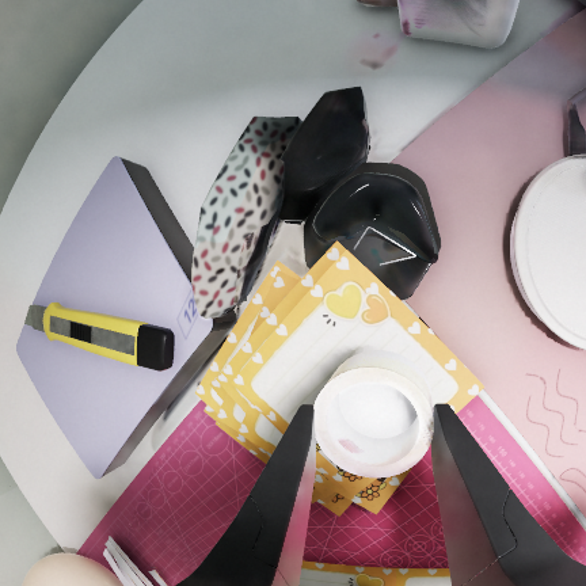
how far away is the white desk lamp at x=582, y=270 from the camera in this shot Depth: 13.4 cm.
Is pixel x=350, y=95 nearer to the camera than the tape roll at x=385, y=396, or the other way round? That would be the tape roll at x=385, y=396.
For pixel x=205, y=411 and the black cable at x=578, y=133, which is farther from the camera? Probably pixel x=205, y=411.
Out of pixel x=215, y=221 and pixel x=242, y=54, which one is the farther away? Farther: pixel x=242, y=54
